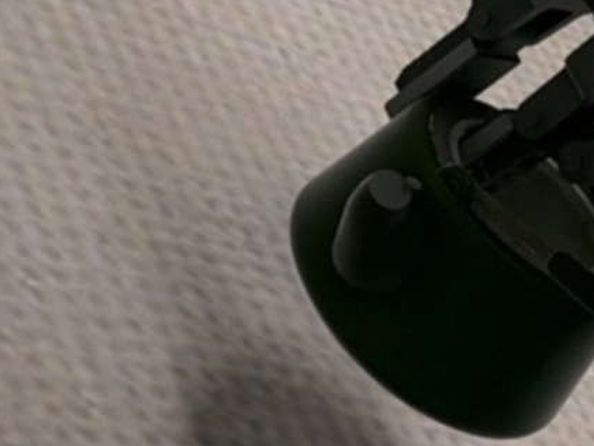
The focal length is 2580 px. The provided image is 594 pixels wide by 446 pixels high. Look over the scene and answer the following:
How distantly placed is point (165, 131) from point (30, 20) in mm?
56

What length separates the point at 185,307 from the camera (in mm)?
779

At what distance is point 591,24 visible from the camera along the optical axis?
45.10 inches

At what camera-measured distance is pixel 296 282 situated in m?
0.832

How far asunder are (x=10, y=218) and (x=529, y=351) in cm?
15.7

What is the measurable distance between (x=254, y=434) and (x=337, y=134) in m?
0.184

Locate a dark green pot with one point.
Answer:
(517, 303)

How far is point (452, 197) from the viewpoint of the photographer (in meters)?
0.696

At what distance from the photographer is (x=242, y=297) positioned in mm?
804

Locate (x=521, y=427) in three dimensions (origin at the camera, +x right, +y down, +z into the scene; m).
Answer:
(0.063, 0.057, 0.724)

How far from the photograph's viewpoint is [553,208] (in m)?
0.768

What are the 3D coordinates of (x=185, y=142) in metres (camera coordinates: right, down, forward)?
(-0.036, -0.026, 0.842)

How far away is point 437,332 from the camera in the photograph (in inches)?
27.55

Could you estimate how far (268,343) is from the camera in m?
0.797
